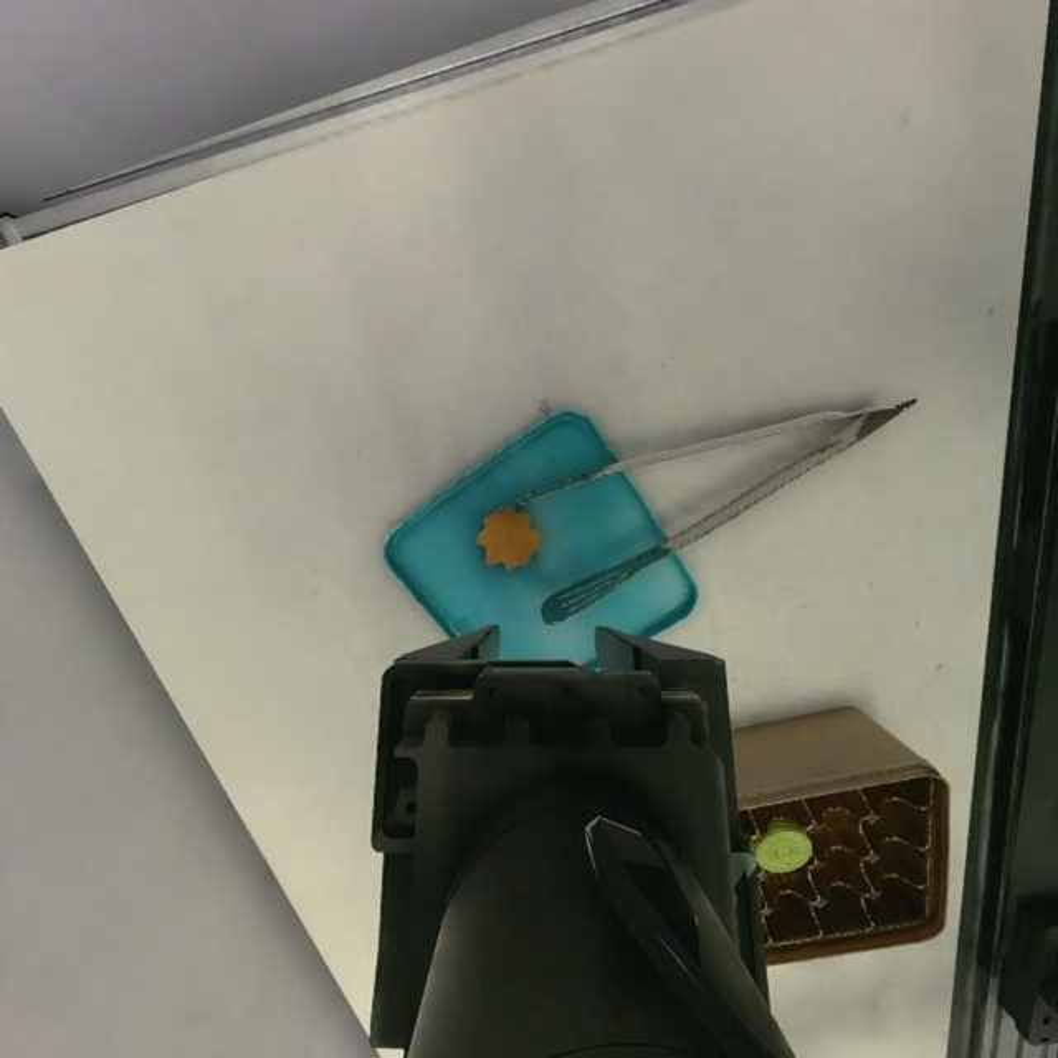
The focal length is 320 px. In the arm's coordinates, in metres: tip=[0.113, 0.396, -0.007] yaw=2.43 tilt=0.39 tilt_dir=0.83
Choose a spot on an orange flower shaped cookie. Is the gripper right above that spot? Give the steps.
Orange flower shaped cookie: at (501, 543)
Where the gripper would land: (542, 589)
Gap right in the picture: about -0.030 m
Gap up in the picture: about 0.043 m
Picture right, in the arm's axes = (cos(yaw), sin(yaw)) = (cos(2.43), sin(2.43)) = (-0.757, 0.653)
Picture up, in the arm's axes = (-sin(yaw), cos(yaw)) = (-0.653, -0.757)
Move = gap right * picture right + gap up * picture up = -0.030 * (-0.757, 0.653) + 0.043 * (-0.653, -0.757) = (-0.005, -0.052) m
New position = tip + move = (0.113, 0.396) + (-0.005, -0.052) = (0.108, 0.344) m
Length of the move = sqrt((-0.005)^2 + (-0.052)^2) = 0.052 m
Lined up (within 0.02 m)? 0.052 >= 0.02, so no
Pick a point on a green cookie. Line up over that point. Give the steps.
Green cookie: at (784, 855)
Where the gripper would land: (542, 589)
Gap right in the picture: about 0.195 m
Gap up in the picture: about -0.206 m
Picture right, in the arm's axes = (cos(yaw), sin(yaw)) = (cos(2.43), sin(2.43)) = (-0.757, 0.653)
Picture up, in the arm's axes = (-sin(yaw), cos(yaw)) = (-0.653, -0.757)
Move = gap right * picture right + gap up * picture up = 0.195 * (-0.757, 0.653) + (-0.206) * (-0.653, -0.757) = (-0.013, 0.283) m
New position = tip + move = (0.113, 0.396) + (-0.013, 0.283) = (0.100, 0.679) m
Length of the move = sqrt((-0.013)^2 + 0.283^2) = 0.283 m
Lined up already (within 0.02 m)? 0.283 >= 0.02, so no
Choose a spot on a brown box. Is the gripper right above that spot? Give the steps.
Brown box: at (802, 756)
Where the gripper would land: (542, 589)
Gap right in the picture: about 0.206 m
Gap up in the picture: about -0.125 m
Picture right, in the arm's axes = (cos(yaw), sin(yaw)) = (cos(2.43), sin(2.43)) = (-0.757, 0.653)
Picture up, in the arm's axes = (-sin(yaw), cos(yaw)) = (-0.653, -0.757)
Move = gap right * picture right + gap up * picture up = 0.206 * (-0.757, 0.653) + (-0.125) * (-0.653, -0.757) = (-0.074, 0.229) m
New position = tip + move = (0.113, 0.396) + (-0.074, 0.229) = (0.039, 0.625) m
Length of the move = sqrt((-0.074)^2 + 0.229^2) = 0.241 m
Lined up (within 0.02 m)? 0.241 >= 0.02, so no
